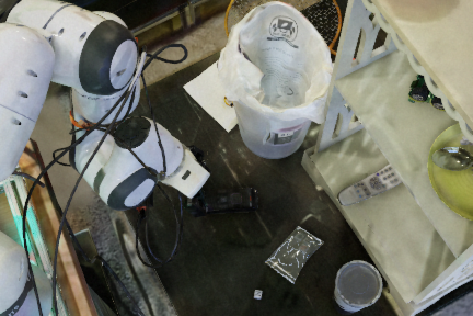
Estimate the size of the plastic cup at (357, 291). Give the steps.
Physical span ≈ 9.6 cm
Edges: (357, 260), (357, 310)
Apparent span = 310 - 260 = 50 px
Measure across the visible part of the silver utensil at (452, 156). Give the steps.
Physical span ≈ 4.0 cm
Edges: (452, 147), (452, 170)
Apparent span = 170 - 147 = 23 px
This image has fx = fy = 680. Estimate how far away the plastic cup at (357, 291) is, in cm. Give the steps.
Depth = focal length · physical span / apparent span = 680 · 9.6 / 50 = 130.6 cm
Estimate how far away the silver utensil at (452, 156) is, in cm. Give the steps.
Depth = focal length · physical span / apparent span = 680 · 4.0 / 23 = 118.3 cm
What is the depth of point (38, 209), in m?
1.26
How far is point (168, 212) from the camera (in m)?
1.57
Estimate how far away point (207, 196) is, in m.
1.56
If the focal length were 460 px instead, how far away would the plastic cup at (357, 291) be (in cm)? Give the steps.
Depth = focal length · physical span / apparent span = 460 · 9.6 / 50 = 88.3 cm
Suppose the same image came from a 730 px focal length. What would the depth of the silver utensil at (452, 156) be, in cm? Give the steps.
Depth = focal length · physical span / apparent span = 730 · 4.0 / 23 = 127.0 cm
